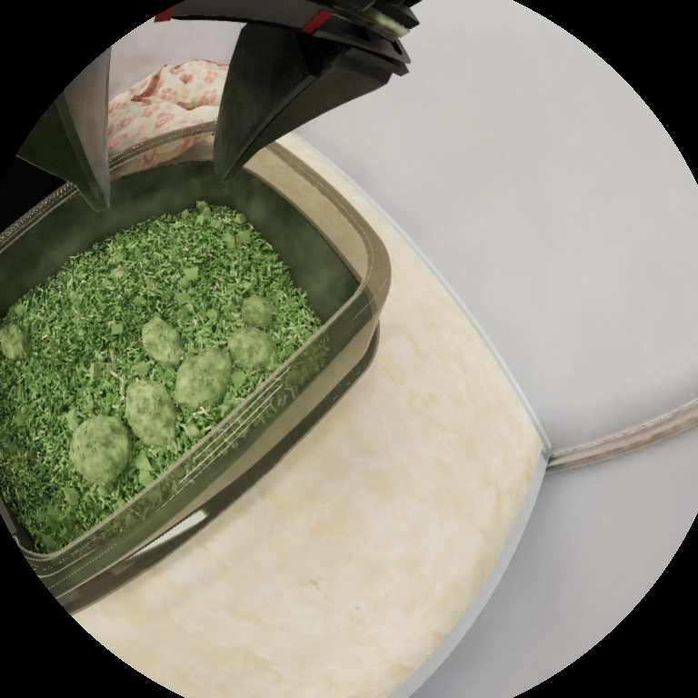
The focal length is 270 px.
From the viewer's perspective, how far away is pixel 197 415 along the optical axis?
0.469 feet

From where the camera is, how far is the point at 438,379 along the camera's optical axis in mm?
281

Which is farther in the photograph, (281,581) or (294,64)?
(281,581)

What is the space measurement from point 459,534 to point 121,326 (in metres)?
0.351

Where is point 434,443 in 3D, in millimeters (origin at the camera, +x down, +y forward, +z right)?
(93, 243, 85)

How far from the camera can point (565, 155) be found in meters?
0.186

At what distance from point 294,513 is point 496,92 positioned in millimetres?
513

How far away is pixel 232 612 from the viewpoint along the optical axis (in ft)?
0.349

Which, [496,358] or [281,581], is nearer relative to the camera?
[281,581]

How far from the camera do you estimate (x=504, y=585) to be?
225 mm

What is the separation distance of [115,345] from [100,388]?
0.033m

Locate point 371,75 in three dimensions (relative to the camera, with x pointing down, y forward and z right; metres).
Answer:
(-0.071, 0.043, 0.006)

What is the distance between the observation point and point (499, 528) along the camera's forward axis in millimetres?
231

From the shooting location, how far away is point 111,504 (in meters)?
0.098

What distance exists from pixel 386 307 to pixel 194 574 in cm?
30.6

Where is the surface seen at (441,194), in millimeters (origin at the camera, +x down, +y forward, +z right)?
(-232, 337, 139)

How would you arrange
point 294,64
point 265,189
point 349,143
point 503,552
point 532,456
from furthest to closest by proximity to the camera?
point 349,143 > point 532,456 > point 503,552 > point 265,189 > point 294,64

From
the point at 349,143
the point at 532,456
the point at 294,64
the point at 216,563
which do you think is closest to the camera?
the point at 294,64

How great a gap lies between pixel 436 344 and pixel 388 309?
0.238ft

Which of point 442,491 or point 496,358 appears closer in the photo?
point 442,491

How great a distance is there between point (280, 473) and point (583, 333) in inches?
16.07

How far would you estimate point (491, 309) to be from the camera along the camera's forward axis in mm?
371

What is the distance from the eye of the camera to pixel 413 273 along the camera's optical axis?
347 millimetres
